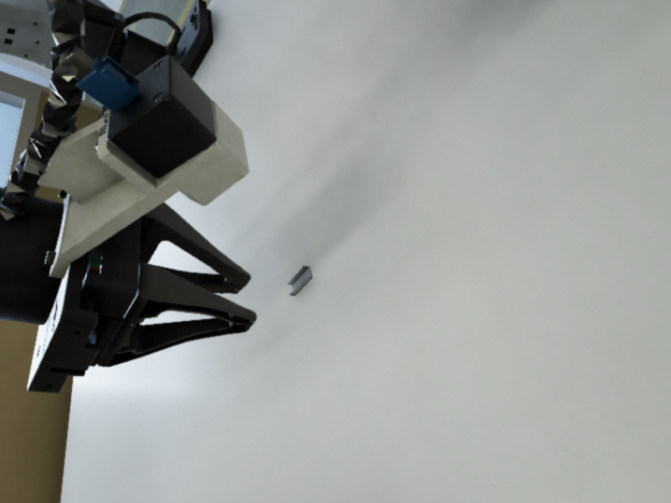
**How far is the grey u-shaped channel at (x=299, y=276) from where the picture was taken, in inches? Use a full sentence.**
The photo places the grey u-shaped channel at (x=299, y=276) at a depth of 12.6 inches.

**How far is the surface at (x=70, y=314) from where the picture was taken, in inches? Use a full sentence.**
The photo places the surface at (x=70, y=314) at a depth of 7.1 inches.

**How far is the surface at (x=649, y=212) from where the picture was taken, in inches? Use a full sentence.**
The photo places the surface at (x=649, y=212) at a depth of 6.5 inches.

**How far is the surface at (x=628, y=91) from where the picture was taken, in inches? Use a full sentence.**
The photo places the surface at (x=628, y=91) at a depth of 7.0 inches.

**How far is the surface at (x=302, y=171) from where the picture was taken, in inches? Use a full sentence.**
The photo places the surface at (x=302, y=171) at a depth of 13.7 inches.

